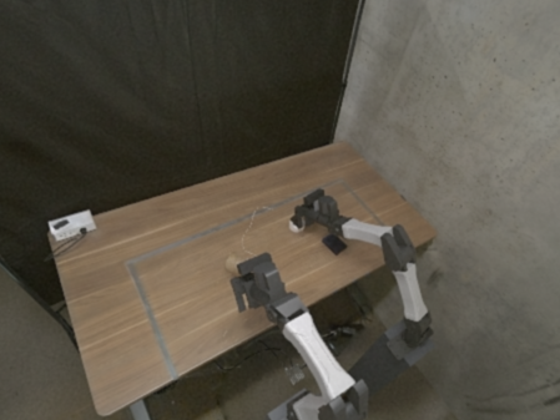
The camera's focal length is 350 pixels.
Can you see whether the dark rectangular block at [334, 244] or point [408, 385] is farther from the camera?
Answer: point [408, 385]
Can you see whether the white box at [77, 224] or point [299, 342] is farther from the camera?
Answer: the white box at [77, 224]
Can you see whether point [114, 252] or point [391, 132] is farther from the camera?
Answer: point [391, 132]
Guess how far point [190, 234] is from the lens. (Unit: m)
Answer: approx. 1.45 meters
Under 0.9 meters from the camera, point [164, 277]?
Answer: nope
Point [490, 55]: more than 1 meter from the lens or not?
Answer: yep
